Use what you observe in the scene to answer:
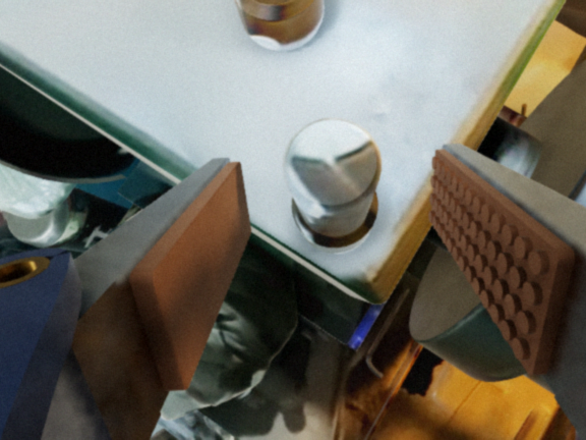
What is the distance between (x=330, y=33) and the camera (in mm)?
156

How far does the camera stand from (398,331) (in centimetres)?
39.0

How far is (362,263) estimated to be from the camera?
136 millimetres

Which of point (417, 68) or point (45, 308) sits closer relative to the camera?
point (45, 308)

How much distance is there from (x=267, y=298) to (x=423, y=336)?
18.0 centimetres

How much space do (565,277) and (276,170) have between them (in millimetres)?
115

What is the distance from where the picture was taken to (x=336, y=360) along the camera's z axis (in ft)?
1.289

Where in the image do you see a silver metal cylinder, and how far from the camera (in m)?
(324, 154), 0.081 m

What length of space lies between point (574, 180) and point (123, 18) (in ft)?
0.642

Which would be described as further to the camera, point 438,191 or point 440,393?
point 440,393

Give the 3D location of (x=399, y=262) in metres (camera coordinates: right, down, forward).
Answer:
(0.040, 0.016, 0.134)

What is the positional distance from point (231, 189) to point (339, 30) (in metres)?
0.108

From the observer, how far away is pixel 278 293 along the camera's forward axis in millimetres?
350

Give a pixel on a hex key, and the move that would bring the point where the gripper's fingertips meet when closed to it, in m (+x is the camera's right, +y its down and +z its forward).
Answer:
[367, 360], offset (0.067, 0.155, 0.284)

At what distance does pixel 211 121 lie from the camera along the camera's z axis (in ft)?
0.507

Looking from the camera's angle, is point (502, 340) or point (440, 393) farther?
point (440, 393)

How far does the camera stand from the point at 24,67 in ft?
0.557

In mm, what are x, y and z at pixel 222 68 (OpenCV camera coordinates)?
(-29, -64, 159)

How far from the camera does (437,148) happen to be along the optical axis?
0.141m
